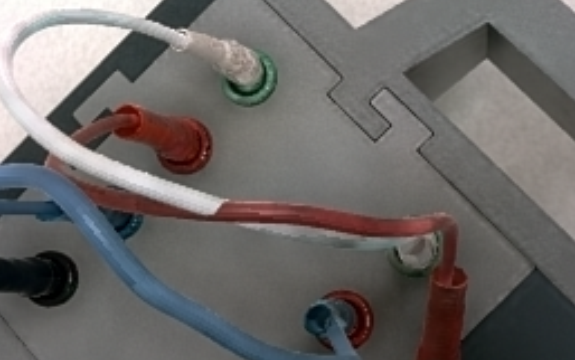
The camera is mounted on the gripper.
If I drew a straight line from the surface at (108, 336) to the surface at (417, 36), how long would it be, in cm?
Answer: approx. 10.1 centimetres
Would you say the surface at (108, 336) sits under 9 centimetres away from the camera? (yes/no)
Answer: no
What depth does the camera see the surface at (251, 83) at, in cm?
Answer: approx. 17.1 centimetres
What distance is the surface at (372, 39) from the camera at, in cm?
Answer: approx. 17.0 centimetres
How far is the surface at (251, 83) away from the surface at (372, 39), in cm?
Answer: approx. 3.0 centimetres
Not the pixel distance, the real one: how far is the surface at (189, 5) from the surface at (330, 159), in cm?
Answer: approx. 5.3 centimetres
Depth estimate for the surface at (350, 63), please. (Unit: cm)
Answer: approx. 17.1 centimetres
What is the depth value of the surface at (189, 5), in cm?
Answer: approx. 18.3 centimetres
